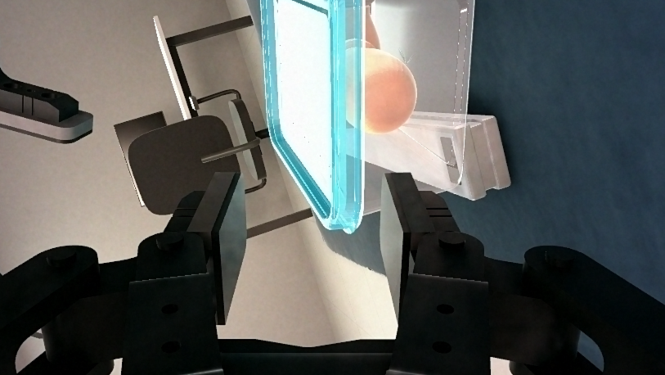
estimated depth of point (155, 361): 0.077 m
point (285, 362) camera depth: 0.086 m
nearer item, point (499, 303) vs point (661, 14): point (499, 303)
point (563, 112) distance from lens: 0.213 m
